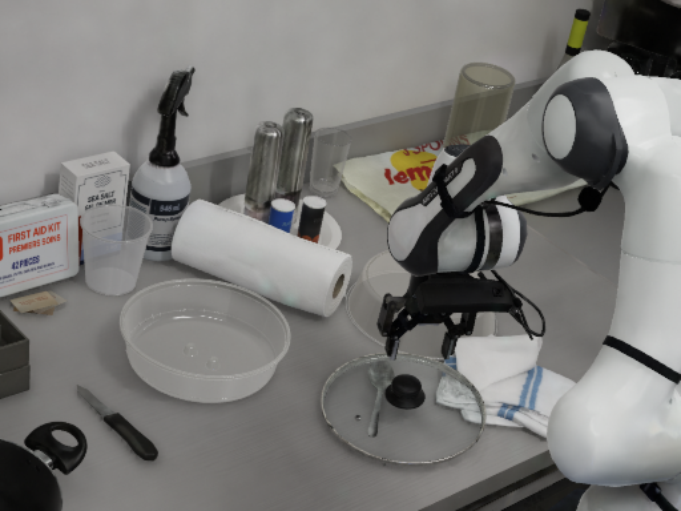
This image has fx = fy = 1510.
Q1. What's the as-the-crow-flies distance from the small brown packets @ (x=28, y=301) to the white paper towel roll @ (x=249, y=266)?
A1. 0.35 m

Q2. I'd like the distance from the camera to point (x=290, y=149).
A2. 2.58 m

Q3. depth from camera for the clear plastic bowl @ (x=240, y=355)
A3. 2.31 m

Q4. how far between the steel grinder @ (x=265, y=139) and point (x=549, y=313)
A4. 0.57 m

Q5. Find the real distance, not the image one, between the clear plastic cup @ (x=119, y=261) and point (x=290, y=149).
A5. 0.40 m

